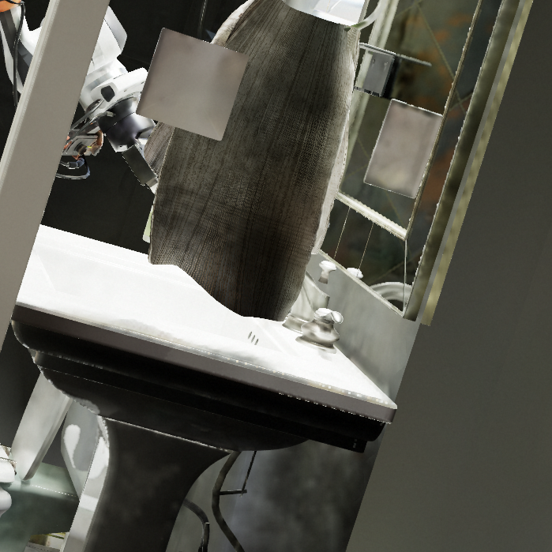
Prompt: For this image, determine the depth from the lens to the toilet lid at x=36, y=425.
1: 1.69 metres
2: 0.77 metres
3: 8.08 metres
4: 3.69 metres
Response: 4

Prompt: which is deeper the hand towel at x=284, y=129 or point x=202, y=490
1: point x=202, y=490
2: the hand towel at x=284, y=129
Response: 1

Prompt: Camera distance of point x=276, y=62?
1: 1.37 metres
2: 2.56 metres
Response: 2

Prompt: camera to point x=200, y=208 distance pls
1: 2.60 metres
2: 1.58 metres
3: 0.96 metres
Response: 1

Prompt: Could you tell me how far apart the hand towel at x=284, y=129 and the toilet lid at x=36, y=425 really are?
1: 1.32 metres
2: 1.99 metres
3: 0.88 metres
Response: 1

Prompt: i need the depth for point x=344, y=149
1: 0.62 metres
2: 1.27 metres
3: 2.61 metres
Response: 3

